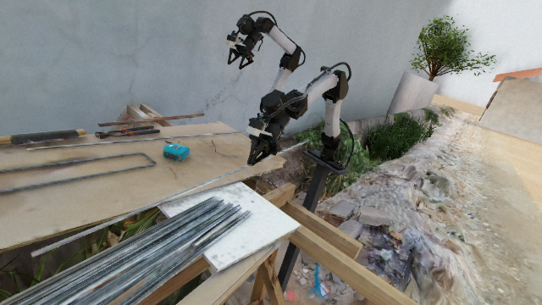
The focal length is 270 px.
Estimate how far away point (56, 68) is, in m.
1.252
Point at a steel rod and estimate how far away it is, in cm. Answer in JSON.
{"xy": [60, 242], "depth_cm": 40.3}
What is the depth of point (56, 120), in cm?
133.8
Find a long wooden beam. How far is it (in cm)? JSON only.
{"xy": [220, 290], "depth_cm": 53.0}
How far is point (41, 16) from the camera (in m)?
1.139
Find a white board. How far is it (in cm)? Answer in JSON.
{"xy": [235, 245], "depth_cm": 62.7}
